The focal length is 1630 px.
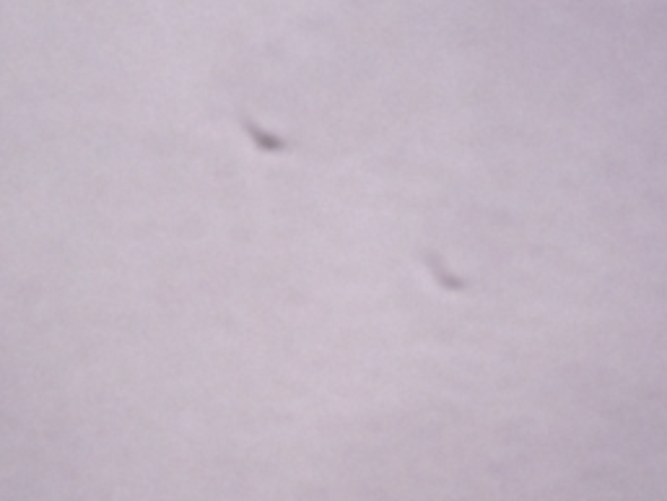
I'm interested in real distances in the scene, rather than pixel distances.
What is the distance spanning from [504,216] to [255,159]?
20 mm

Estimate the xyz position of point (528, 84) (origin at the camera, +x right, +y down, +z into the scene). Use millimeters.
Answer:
(14, -12, 122)

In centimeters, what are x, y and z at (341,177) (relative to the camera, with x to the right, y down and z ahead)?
(0.1, -0.6, 12.5)

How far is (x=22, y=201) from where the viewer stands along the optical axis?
12.5cm

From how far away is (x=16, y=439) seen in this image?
0.138 meters

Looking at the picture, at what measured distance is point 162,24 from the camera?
0.117 m

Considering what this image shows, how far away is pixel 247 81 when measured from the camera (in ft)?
0.394

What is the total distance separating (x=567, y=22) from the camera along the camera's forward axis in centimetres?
11.9

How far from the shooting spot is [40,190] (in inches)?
4.90

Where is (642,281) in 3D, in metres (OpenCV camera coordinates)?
(0.025, 0.003, 0.132)

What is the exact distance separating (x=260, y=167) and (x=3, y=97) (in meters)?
0.020

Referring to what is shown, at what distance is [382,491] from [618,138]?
0.039 metres

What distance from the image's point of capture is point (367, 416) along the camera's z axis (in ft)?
0.455

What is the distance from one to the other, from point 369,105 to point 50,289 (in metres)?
0.030

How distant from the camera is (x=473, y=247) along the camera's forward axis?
0.425ft

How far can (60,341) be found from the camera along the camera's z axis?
5.22 inches
